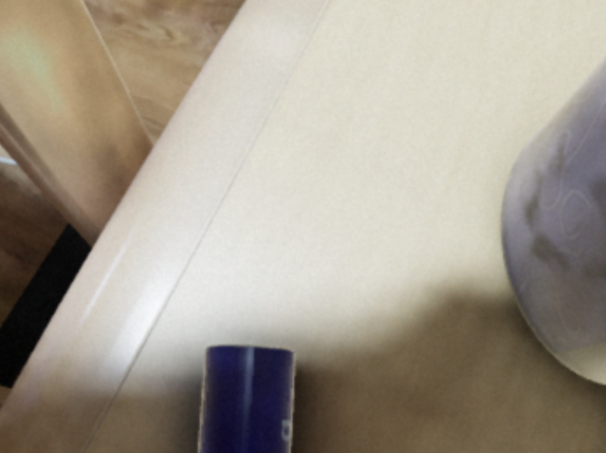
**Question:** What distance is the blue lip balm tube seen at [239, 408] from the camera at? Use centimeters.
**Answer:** The blue lip balm tube seen at [239, 408] appears at a camera distance of 10.4 cm.

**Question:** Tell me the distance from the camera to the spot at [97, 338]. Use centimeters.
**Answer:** The depth of the spot at [97, 338] is 12.2 cm.

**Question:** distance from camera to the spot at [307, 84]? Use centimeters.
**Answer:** Measured from the camera, the spot at [307, 84] is 14.6 cm away.

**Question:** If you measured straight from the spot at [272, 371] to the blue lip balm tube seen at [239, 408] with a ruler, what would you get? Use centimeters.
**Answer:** Between the spot at [272, 371] and the blue lip balm tube seen at [239, 408], the distance is 0.9 cm.

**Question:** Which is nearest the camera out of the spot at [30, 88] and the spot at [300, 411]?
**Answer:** Between the spot at [30, 88] and the spot at [300, 411], the lens is nearest to the spot at [30, 88].

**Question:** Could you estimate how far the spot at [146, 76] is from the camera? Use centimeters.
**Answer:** In this image, the depth of the spot at [146, 76] is roughly 100.0 cm.

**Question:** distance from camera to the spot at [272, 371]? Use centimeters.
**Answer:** The spot at [272, 371] sits 10.8 cm from the camera.

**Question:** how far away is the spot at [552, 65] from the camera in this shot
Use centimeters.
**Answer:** Relative to the camera, the spot at [552, 65] sits at a depth of 15.7 cm.

